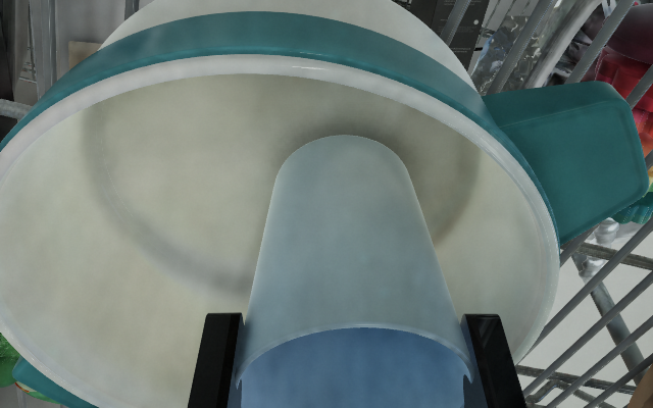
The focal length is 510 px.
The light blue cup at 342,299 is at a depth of 92 mm.
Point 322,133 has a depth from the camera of 151 mm.
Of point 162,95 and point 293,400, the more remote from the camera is point 162,95.
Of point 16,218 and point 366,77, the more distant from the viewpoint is point 16,218.
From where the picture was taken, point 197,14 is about 96 mm away.
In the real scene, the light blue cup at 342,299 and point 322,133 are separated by 70 mm, point to point.
